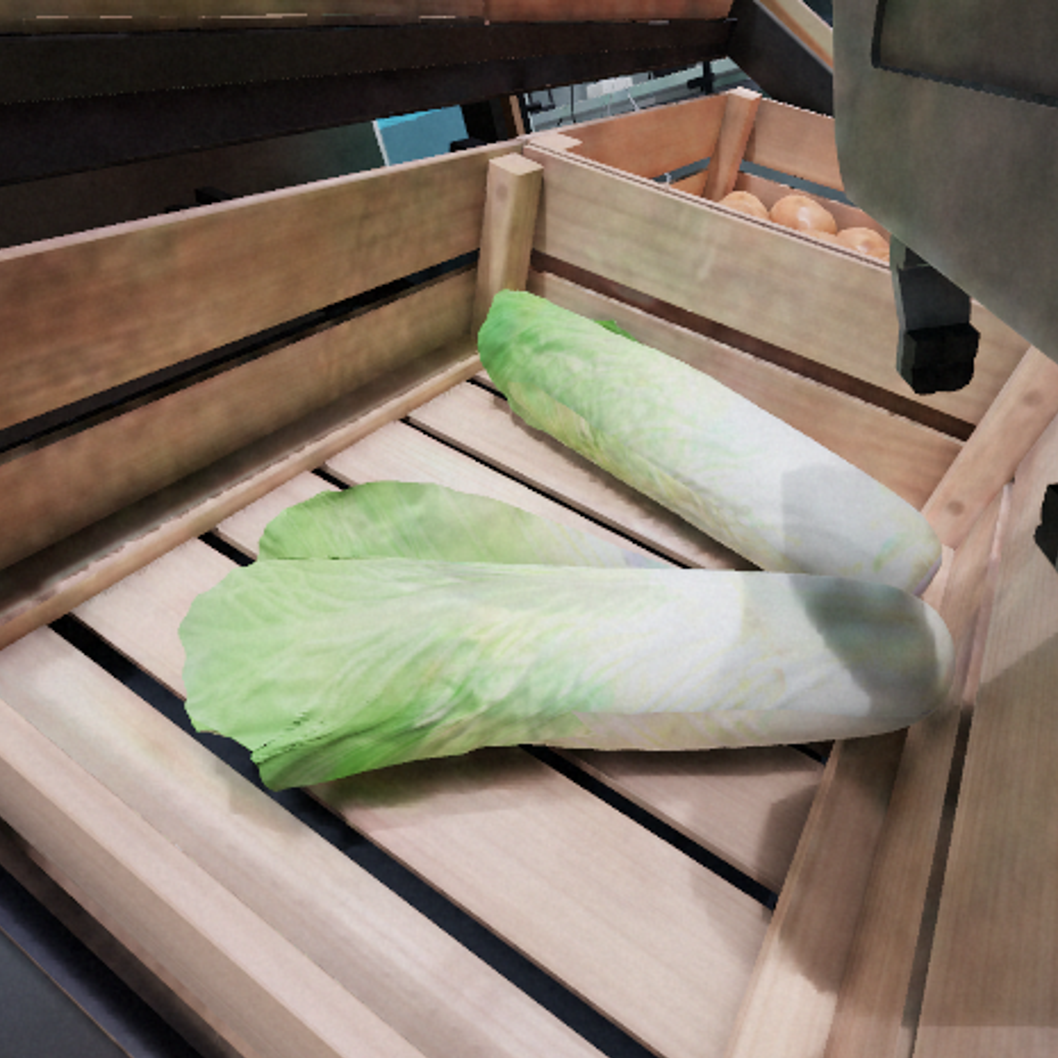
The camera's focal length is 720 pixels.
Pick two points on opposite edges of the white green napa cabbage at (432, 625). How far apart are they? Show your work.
Physical size ~ 27.0 cm
Endpoints: (184, 648), (890, 584)
Size in the image = sqrt((890 - 184)**2 + (648 - 584)**2) = 709 px
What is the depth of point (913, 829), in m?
0.248
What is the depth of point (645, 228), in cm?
45.6
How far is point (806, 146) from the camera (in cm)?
77.1
